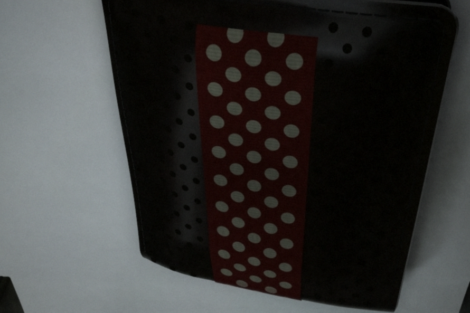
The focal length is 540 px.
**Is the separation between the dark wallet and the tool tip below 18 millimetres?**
Nope.

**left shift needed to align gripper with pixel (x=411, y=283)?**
Nope.

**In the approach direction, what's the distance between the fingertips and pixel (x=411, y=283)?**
About 49 millimetres.

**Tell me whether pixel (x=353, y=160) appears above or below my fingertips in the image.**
Above.

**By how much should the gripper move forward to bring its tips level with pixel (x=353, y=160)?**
About 32 millimetres.

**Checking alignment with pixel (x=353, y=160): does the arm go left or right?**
Right.

